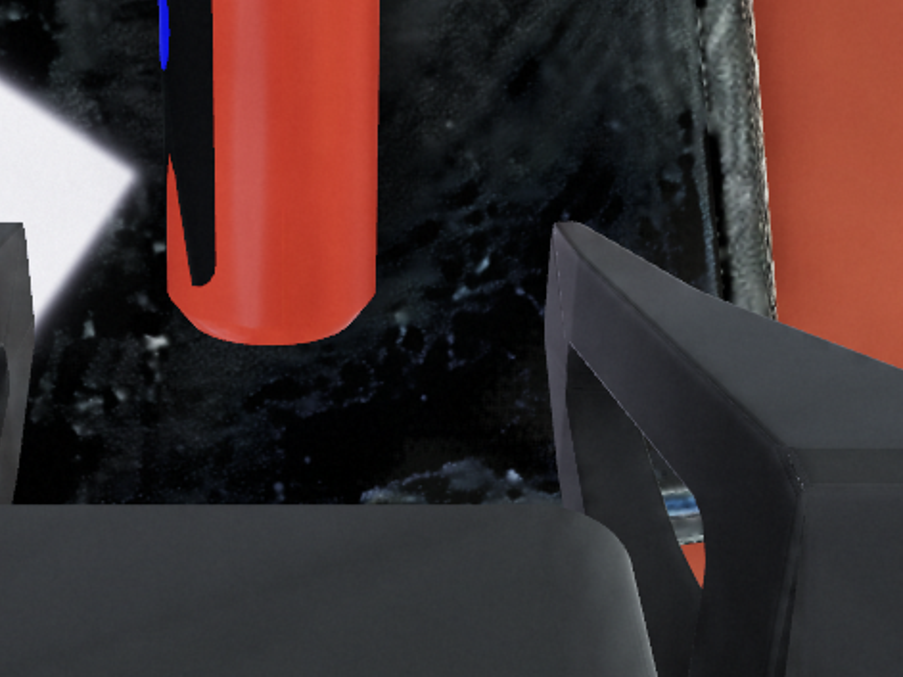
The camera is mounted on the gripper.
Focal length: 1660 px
> how much further forward from the fingertips to the point at column 627, row 154
Answer in cm. Round it.
Close to 6 cm.
> Based on this wrist cam shot, is the point at column 627, row 154 left of where the TCP is now? Answer yes or no.
No
